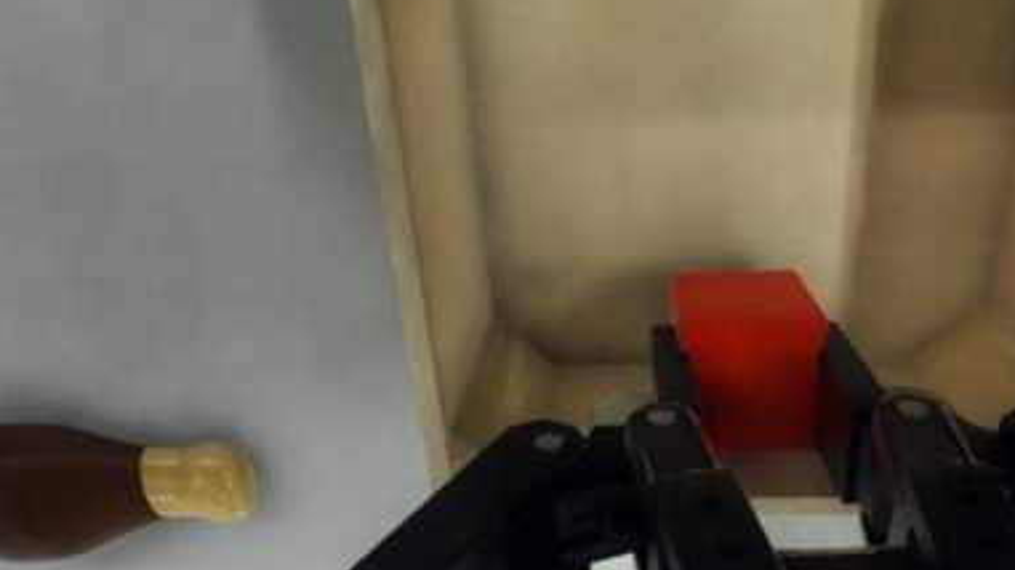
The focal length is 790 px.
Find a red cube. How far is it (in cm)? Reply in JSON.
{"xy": [739, 312], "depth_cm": 15.6}
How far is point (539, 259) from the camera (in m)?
0.19
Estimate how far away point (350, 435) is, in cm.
22.2
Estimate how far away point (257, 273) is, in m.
0.20
